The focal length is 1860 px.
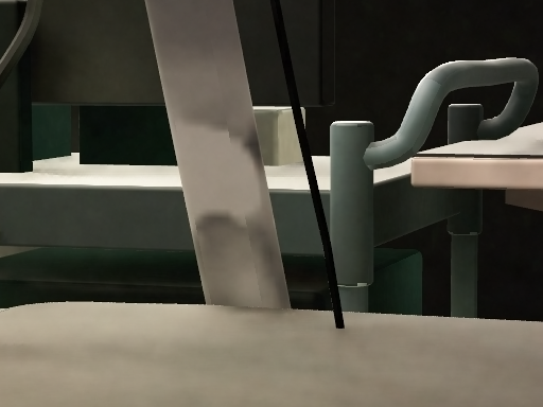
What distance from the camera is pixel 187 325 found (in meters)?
0.651

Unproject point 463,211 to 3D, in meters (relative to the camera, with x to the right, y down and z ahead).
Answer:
(0.177, 0.007, 1.715)

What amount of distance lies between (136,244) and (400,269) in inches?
11.66

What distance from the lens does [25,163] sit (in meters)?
1.575

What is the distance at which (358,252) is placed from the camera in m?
1.359

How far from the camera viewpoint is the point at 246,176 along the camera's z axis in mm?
690

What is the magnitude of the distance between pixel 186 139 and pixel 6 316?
92 mm

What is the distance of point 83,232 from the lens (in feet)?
4.709

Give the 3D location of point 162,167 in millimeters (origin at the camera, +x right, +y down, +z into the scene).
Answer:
(-95, -31, 1621)

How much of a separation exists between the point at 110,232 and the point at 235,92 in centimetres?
75.5

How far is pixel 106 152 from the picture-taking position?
1.666 meters

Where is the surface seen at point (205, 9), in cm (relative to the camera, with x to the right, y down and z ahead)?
(-2.4, -7.0, 67.4)

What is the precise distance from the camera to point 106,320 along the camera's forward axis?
0.664 meters

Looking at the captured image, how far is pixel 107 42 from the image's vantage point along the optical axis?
1564 millimetres

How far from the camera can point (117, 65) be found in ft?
5.128
